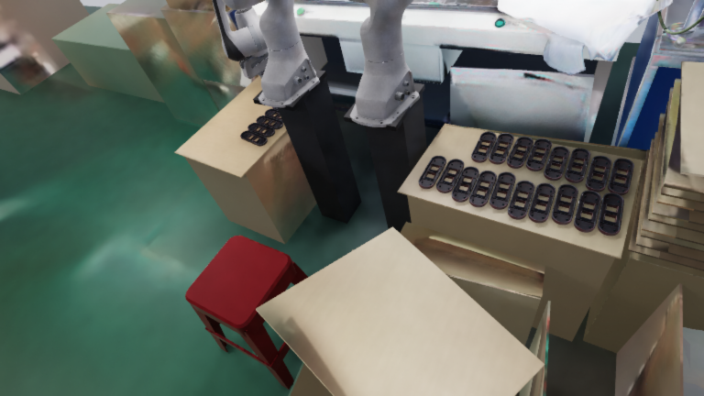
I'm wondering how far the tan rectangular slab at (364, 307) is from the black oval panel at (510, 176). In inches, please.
22.2 inches

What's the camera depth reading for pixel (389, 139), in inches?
50.2 inches

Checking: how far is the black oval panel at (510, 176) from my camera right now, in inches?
45.3 inches

